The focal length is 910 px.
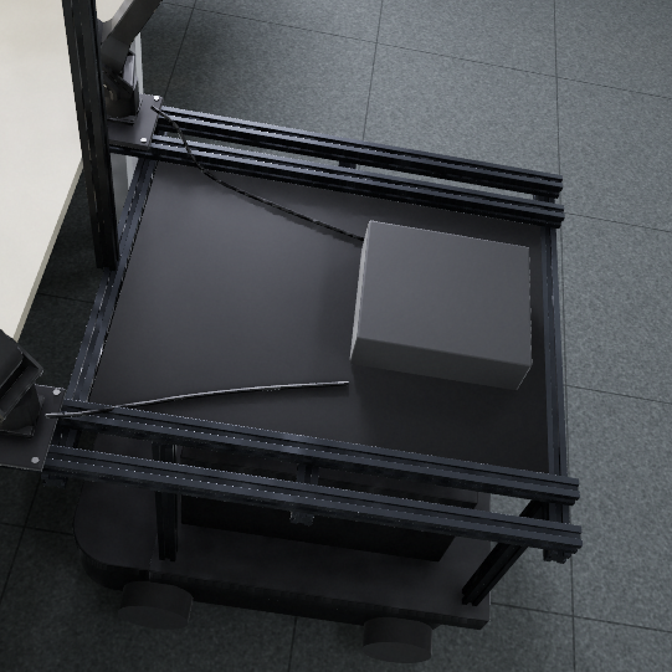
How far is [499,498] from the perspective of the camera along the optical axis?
6.918 ft

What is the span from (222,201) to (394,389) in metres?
0.439

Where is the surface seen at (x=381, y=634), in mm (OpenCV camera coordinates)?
(90, 585, 1764)

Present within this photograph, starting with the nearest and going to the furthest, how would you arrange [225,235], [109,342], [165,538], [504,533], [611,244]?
[504,533]
[109,342]
[225,235]
[165,538]
[611,244]

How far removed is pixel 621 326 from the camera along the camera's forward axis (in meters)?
2.452

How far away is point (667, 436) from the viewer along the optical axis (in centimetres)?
227.2

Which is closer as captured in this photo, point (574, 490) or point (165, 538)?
point (574, 490)

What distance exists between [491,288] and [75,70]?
26.54 inches

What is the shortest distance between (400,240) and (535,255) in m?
0.264

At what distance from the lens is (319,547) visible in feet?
5.634

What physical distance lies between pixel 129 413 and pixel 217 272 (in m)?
0.294

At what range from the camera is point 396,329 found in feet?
4.355

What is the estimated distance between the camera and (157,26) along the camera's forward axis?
2.872m

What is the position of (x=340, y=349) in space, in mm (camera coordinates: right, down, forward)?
(8, 21, 1378)

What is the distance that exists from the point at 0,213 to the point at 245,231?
0.384 meters

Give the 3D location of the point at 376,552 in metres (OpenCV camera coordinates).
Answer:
(0.078, 0.412, 1.720)

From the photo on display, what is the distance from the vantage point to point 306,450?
1.247 metres

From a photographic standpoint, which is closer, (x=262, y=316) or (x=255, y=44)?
(x=262, y=316)

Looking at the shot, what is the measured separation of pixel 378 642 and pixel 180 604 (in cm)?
39.3

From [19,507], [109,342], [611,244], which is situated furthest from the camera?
[611,244]

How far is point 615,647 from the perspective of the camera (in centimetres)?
194.5

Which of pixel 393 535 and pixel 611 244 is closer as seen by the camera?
pixel 393 535

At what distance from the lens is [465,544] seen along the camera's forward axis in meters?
1.762
